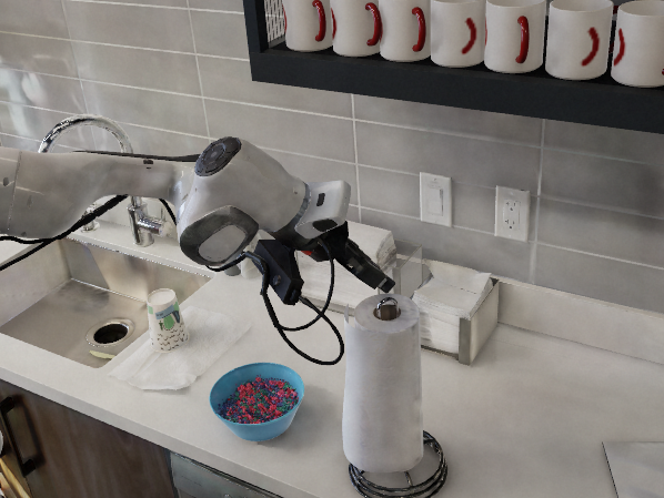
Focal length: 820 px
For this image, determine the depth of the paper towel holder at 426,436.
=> roughly 1.44 m
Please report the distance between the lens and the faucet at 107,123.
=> roughly 1.96 m
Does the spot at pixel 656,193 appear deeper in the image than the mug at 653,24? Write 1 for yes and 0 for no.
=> 1
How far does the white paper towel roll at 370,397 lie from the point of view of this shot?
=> roughly 1.27 m
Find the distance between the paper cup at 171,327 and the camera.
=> roughly 1.71 m
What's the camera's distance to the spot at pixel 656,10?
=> roughly 1.10 m
